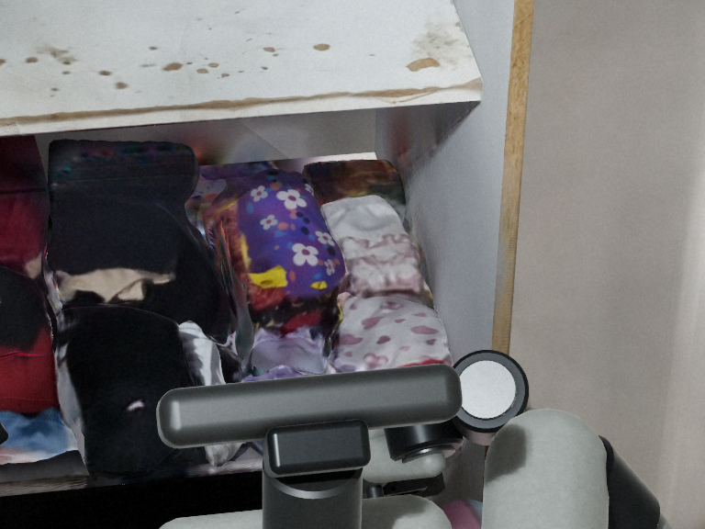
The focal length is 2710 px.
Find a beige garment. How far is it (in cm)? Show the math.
Position in the image: (63, 285)
Endpoints: (53, 285), (152, 299)
Size in pixels = sqrt((152 - 53)**2 + (299 - 285)**2) = 100 px
Physical size ~ 9.4 cm
Depth = focal length * physical size / size in pixels = 2710 * 9.4 / 100 = 254.7 cm
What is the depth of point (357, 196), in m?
2.633
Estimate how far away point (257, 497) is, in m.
2.842
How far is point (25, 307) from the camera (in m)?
2.420
